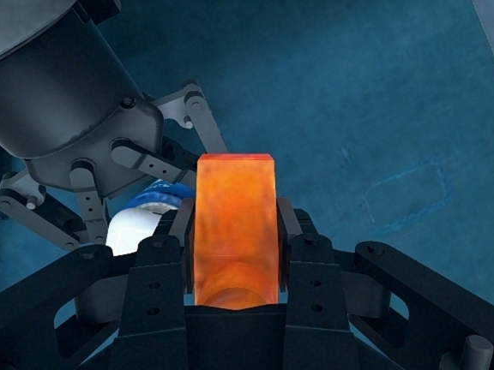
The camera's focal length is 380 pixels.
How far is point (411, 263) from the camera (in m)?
0.103
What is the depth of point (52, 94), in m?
0.166
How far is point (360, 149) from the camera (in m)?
0.347
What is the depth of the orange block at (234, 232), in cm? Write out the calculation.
Actual span ~ 2.9 cm
Edge pixels: (194, 232), (277, 232)
Apparent span = 277 - 194 = 83 px
Depth = focal length * actual span / apparent span = 380 * 2.9 / 83 = 13.3 cm
